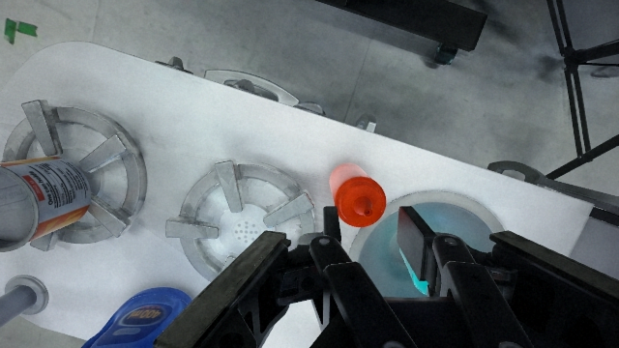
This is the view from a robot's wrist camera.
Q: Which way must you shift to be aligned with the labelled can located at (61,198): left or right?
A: Left.
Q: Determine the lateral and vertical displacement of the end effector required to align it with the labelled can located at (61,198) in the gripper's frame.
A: Left: 22.7 cm, then down: 1.4 cm.
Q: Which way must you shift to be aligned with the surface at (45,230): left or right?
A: Left.
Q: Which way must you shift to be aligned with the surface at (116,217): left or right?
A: Left.
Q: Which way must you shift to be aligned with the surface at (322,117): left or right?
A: Left.
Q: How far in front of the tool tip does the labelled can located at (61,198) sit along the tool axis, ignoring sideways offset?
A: 7.1 cm.
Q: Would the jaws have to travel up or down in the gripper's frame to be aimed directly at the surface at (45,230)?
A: Down.
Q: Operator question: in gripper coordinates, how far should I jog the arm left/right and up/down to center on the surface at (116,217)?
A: Left: 20.7 cm, then down: 4.3 cm.
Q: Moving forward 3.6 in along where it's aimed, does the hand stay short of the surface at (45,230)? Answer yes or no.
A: No.
